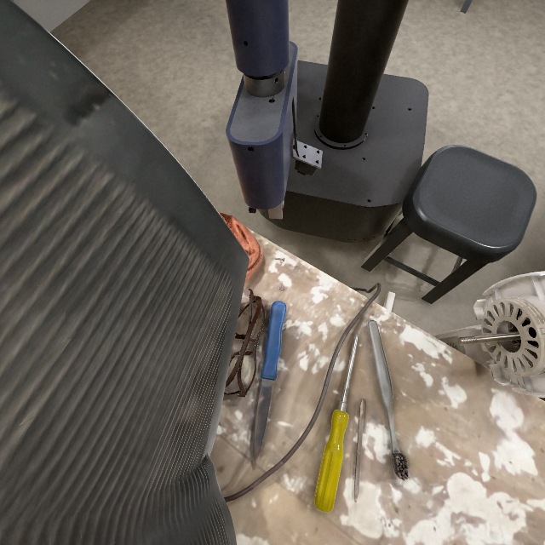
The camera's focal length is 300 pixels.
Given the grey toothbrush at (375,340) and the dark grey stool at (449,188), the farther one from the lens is the dark grey stool.
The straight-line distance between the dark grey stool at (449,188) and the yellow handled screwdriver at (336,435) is 82.0 centimetres.
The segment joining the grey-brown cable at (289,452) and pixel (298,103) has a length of 112.2 centimetres.
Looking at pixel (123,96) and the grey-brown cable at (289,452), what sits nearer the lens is the grey-brown cable at (289,452).
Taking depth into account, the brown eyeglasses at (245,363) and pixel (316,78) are 113.8 centimetres apart.
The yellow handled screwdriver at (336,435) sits 38.3 centimetres from the camera.
